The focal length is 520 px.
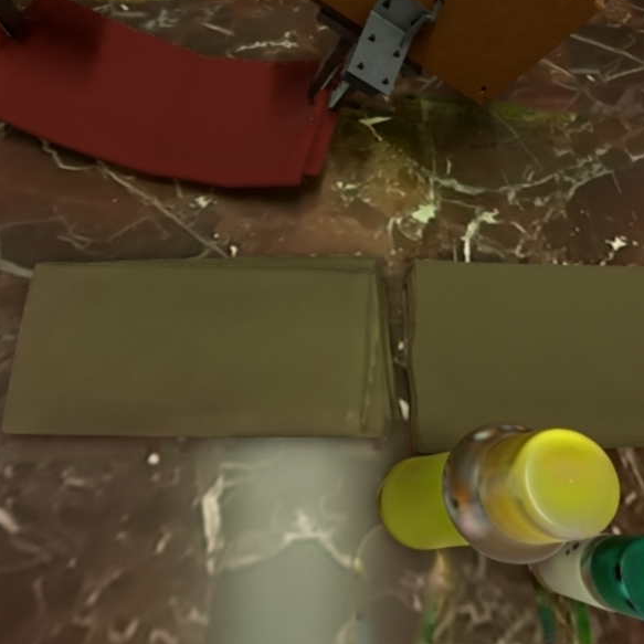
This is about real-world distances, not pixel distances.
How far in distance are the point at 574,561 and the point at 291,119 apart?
0.334 metres

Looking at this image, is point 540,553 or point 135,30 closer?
point 540,553

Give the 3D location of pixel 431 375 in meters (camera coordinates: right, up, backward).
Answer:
(0.074, -0.036, -0.351)

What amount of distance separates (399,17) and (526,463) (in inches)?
9.37

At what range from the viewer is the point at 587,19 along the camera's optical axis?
0.833ft

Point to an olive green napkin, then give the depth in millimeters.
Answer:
[336,260], 380 millimeters

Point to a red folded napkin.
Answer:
(206, 115)

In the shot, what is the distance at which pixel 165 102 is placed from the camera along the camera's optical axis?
1.346 feet

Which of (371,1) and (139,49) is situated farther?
(139,49)

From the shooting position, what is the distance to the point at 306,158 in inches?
14.28

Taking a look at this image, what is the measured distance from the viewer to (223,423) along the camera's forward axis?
330mm

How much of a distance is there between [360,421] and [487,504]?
0.545ft

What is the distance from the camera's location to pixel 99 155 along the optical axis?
1.258ft

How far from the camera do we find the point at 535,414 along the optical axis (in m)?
0.345

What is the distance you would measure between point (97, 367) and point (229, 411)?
9.0cm

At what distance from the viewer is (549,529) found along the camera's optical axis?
0.480ft

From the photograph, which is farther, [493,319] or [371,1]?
[493,319]

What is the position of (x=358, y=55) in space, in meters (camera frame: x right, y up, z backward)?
(0.019, 0.142, -0.275)

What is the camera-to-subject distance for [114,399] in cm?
33.1
